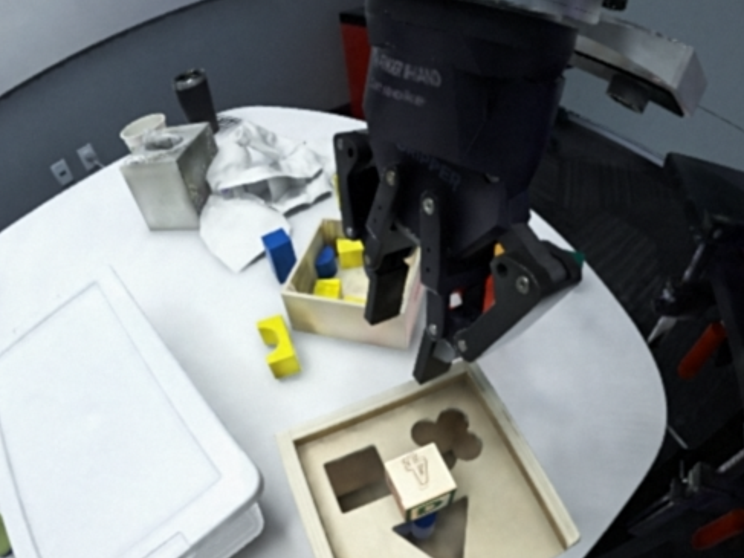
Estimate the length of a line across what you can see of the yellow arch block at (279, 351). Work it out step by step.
Physical size: about 6.7 cm
Edges: (268, 318), (287, 375)
Apparent size = sqrt((287 - 268)^2 + (375 - 318)^2) = 60 px
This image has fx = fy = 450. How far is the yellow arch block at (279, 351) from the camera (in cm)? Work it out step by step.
Distance = focal length * physical size / apparent size = 450 * 6.7 / 60 = 50.2 cm
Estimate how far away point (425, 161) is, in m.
0.167
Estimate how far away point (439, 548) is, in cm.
33.4
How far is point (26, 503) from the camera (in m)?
0.288
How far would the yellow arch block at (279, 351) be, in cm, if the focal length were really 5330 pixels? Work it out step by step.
Distance = focal length * physical size / apparent size = 5330 * 6.7 / 60 = 595.2 cm
